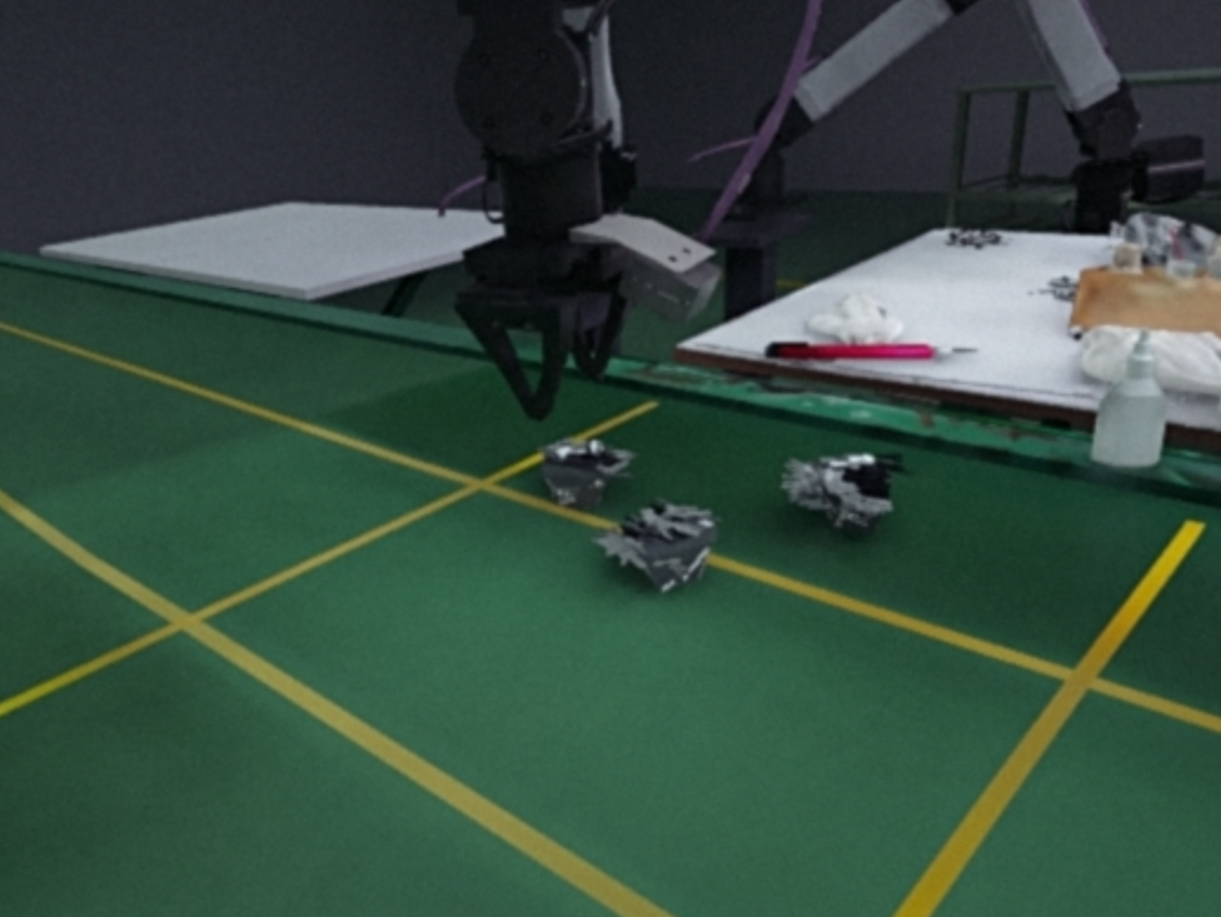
<question>Report the longest visible dimension of the white squeeze bottle seen at [1123, 420].
1: 4 cm
2: 16 cm
3: 7 cm
4: 10 cm</question>
<answer>3</answer>
